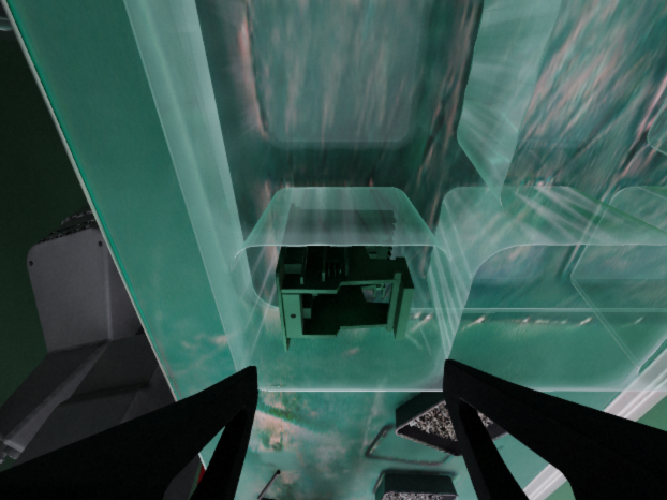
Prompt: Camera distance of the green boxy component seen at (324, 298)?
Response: Roughly 16.6cm.

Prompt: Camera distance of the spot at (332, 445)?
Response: Roughly 34.3cm.

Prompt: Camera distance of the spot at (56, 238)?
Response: Roughly 66.8cm.

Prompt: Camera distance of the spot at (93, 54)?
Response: Roughly 13.2cm.

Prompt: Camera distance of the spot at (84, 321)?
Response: Roughly 66.7cm.

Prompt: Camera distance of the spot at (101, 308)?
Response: Roughly 65.8cm.

